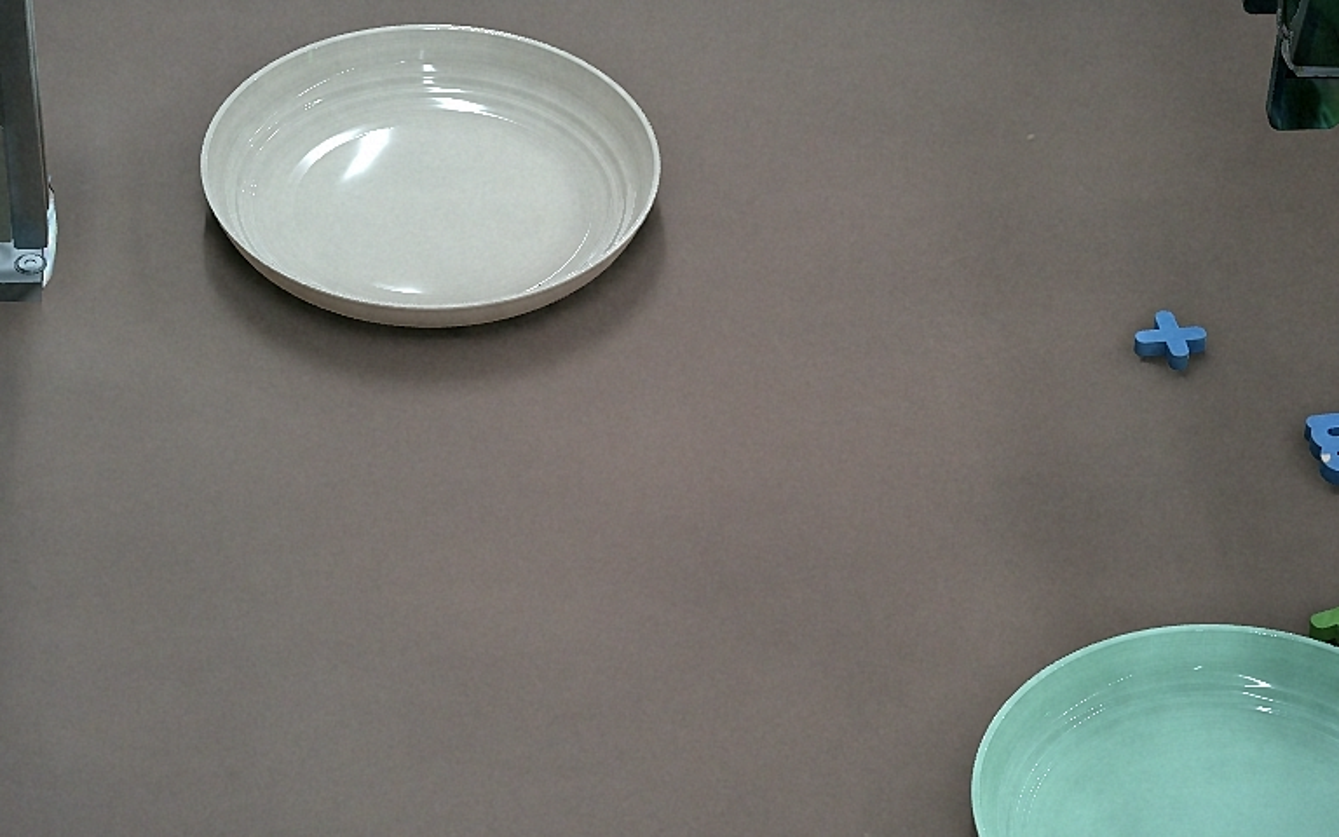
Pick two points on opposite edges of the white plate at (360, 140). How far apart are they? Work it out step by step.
Real size ≈ 19.9 cm
Edge pixels: (200, 176), (660, 176)
Size in pixels = 660 - 200 = 460 px
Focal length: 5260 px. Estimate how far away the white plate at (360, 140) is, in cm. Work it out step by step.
Distance = focal length × real size / size in pixels = 5260 × 19.9 / 460 = 227.6 cm
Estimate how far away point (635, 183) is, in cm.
228.7
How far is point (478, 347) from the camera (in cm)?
222.2
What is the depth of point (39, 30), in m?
2.385
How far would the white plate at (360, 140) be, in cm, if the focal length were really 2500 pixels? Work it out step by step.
Distance = focal length × real size / size in pixels = 2500 × 19.9 / 460 = 108.2 cm
